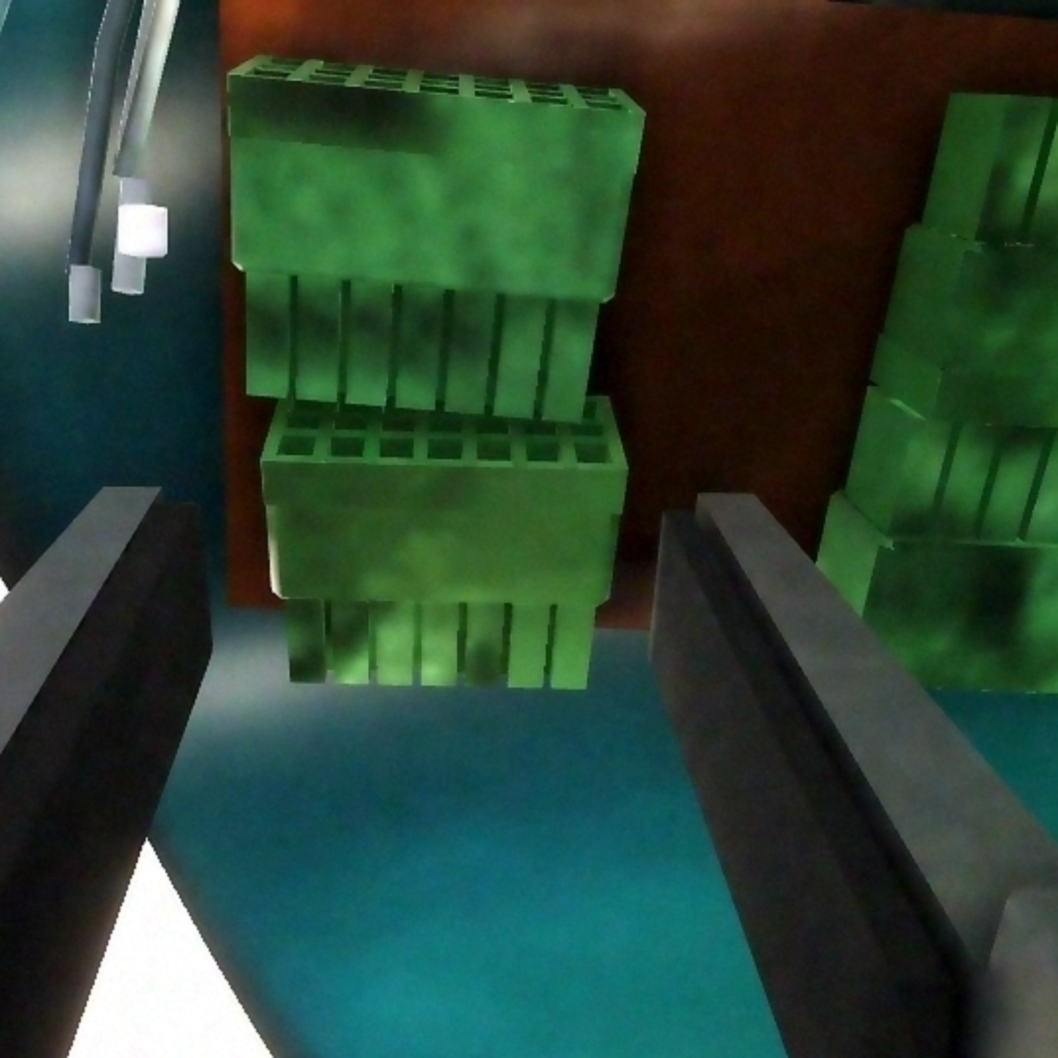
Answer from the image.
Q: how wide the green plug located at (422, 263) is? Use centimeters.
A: About 2.5 cm.
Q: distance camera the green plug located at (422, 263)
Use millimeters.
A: Somewhere near 72 mm.
